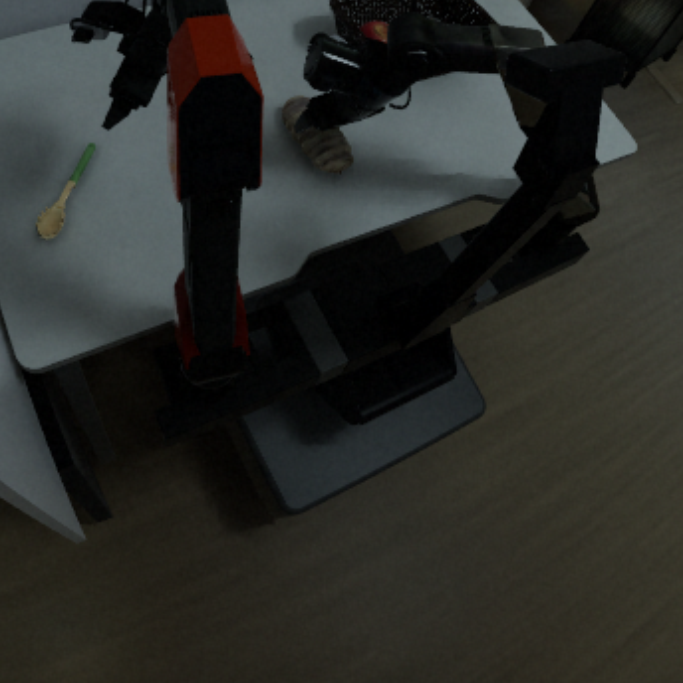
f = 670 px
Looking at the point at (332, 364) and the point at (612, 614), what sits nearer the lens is the point at (332, 364).
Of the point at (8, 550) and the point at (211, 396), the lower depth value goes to the point at (211, 396).
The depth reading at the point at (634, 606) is 1.598 metres.
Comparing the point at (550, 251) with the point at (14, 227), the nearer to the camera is the point at (14, 227).
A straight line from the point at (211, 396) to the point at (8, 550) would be 0.831 metres long.
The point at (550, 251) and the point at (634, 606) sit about 1.076 metres from each other.
